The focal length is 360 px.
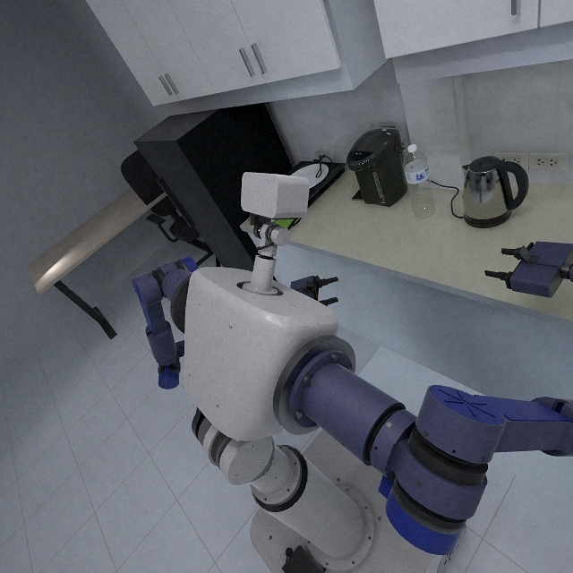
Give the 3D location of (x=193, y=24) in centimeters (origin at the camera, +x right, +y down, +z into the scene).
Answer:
(-37.5, -105.8, 144.4)

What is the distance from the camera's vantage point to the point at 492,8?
77.0 centimetres

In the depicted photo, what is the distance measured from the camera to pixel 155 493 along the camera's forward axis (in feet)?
6.481

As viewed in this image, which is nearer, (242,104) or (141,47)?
(242,104)

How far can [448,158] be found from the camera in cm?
146.7

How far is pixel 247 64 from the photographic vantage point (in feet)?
4.507

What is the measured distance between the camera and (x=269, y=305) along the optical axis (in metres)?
0.586

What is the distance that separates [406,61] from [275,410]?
1.022 metres

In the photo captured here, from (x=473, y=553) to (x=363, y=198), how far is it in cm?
148.6

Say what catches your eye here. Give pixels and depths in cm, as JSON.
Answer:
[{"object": "clear water bottle", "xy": [417, 163], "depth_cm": 132.6}, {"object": "electric kettle", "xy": [489, 194], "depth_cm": 123.2}, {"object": "black thermo pot", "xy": [380, 184], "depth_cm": 157.8}]

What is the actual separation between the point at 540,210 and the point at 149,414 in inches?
95.81

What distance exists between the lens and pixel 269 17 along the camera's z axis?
1.172 metres

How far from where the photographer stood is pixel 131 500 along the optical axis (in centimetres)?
200.7

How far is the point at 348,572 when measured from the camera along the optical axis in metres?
1.127

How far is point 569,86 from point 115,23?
2.033 metres

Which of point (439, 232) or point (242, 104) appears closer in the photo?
point (439, 232)

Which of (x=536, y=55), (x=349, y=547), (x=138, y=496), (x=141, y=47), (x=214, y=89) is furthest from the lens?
(x=138, y=496)

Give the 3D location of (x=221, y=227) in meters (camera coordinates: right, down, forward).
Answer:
(-0.403, -0.364, 2.216)
